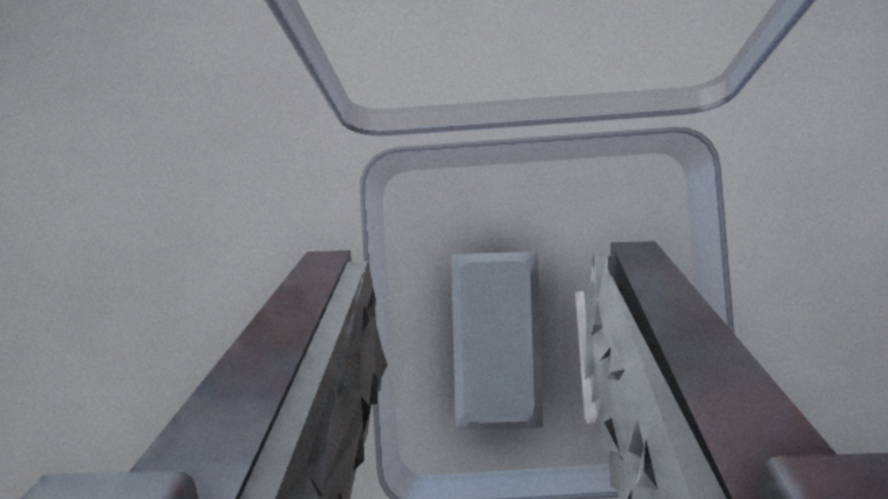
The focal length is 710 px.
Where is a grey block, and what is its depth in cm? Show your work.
Position in the image: (483, 307)
Edge pixels: (494, 252), (499, 428)
Size in pixels = √((499 − 494)² + (428 − 252)²) = 176 px
Physical size ≈ 2.8 cm
Distance = focal length × physical size ÷ size in pixels = 710 × 2.8 ÷ 176 = 11.3 cm
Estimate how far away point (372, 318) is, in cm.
7.0
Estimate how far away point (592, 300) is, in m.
0.069
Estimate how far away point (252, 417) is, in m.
0.045
